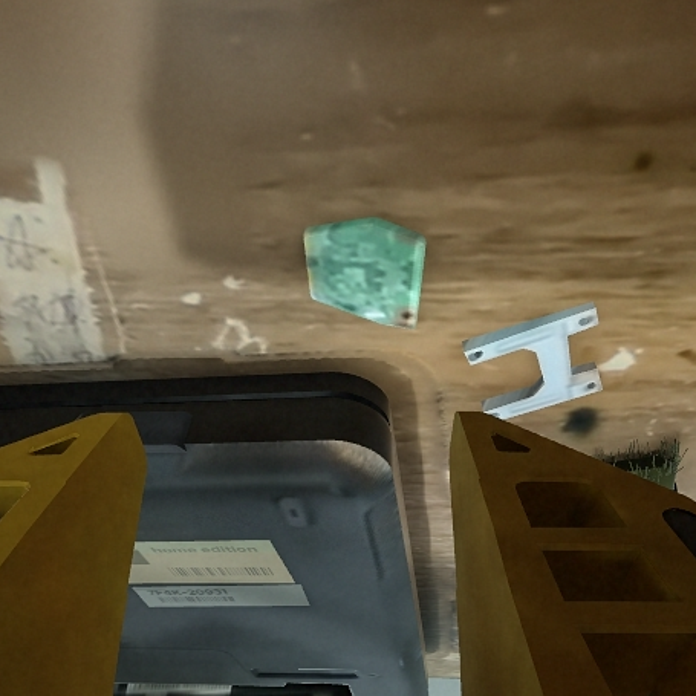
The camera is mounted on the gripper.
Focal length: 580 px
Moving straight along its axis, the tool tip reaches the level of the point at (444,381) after 2 inches.
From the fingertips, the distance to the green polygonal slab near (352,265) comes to 2 inches.
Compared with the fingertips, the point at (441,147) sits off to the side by 1 inch right.
